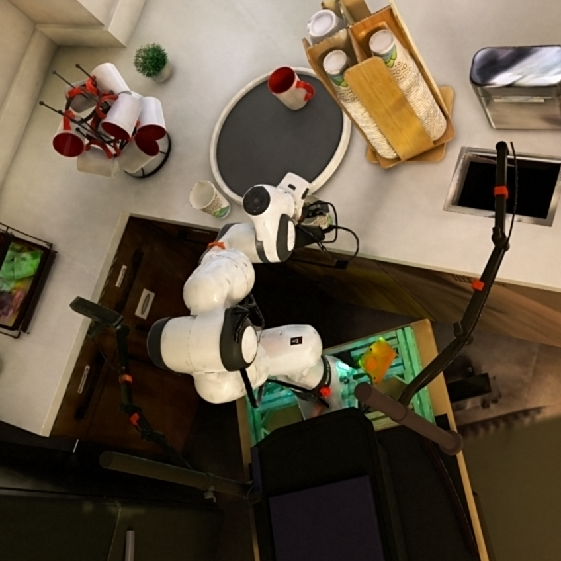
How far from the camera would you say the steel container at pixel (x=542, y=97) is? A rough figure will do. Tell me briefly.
The steel container at pixel (x=542, y=97) appears at a camera distance of 6ft.
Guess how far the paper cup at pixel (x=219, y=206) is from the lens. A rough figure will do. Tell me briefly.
The z-distance from the camera to the paper cup at pixel (x=219, y=206) is 7ft.
